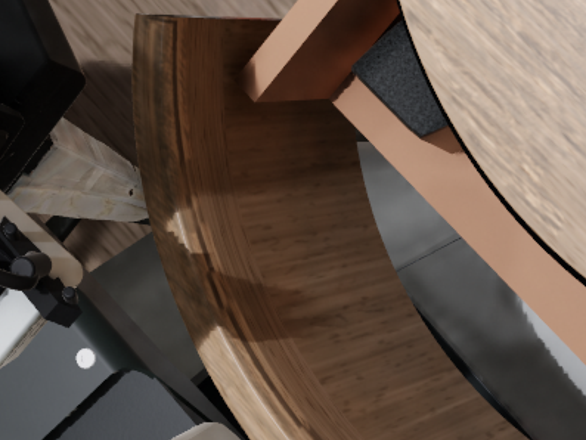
Of the point at (135,269) and the point at (34,76), nearest the camera position is the point at (34,76).
Measured from the camera, the point at (263,46) is 709mm away.
The point at (377,377) appears at a camera distance of 740mm.
